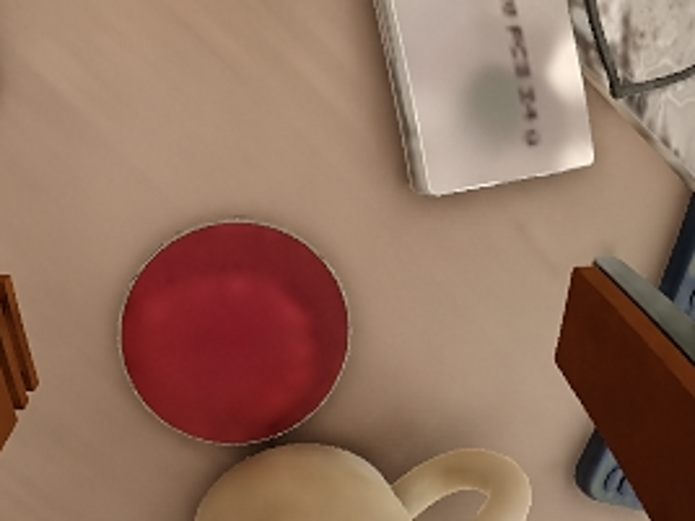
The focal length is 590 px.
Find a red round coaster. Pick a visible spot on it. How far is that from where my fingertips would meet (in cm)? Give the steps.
Where the fingertips would meet: pixel (295, 322), depth ≈ 7.1 cm
Red round coaster: pixel (213, 289), depth ≈ 22.3 cm
Ahead = object depth − fingertip depth = 22.3 − 7.1 = 15.2 cm
Right of the fingertips ≈ -2.8 cm
Down from the fingertips ≈ -0.5 cm
Distance = √(ahead² + right² + down²) = √(15.2² + (-2.8)² + (-0.5)²) = 15.5 cm
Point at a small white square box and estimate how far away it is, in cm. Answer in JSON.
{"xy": [455, 32], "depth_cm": 20.5}
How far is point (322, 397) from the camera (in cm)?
24.0
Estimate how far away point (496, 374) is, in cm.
25.6
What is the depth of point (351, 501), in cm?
19.6
